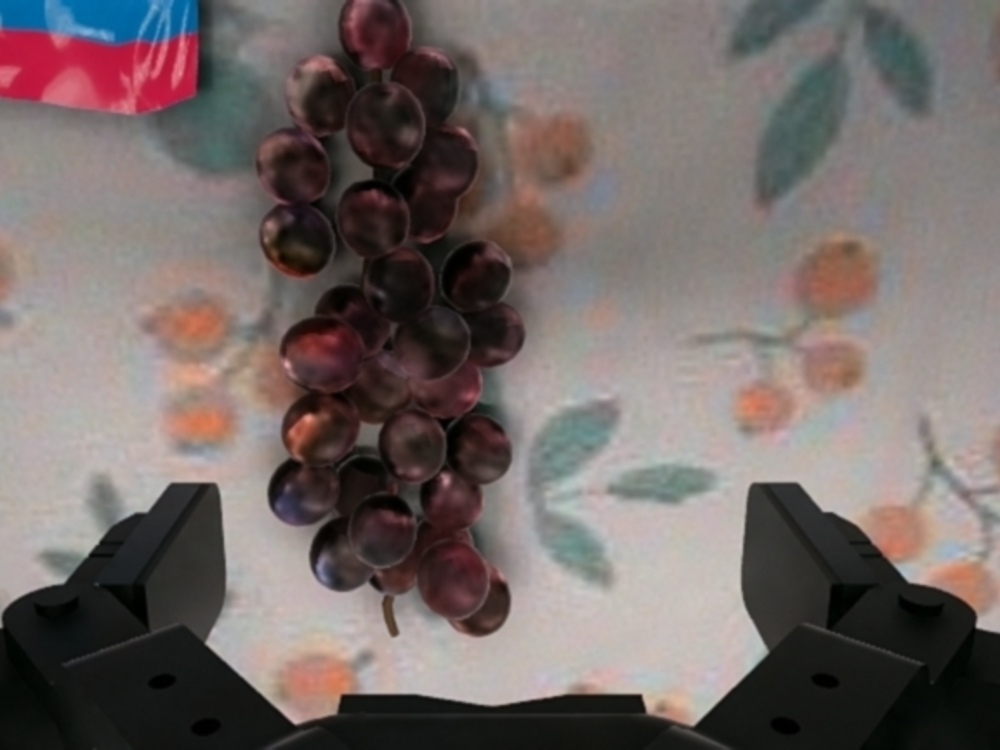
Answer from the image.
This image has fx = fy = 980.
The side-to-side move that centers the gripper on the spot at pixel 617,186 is 36 mm to the right.
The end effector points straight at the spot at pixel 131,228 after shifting 92 mm to the left and 36 mm up.
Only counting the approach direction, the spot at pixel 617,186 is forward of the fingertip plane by 108 mm.
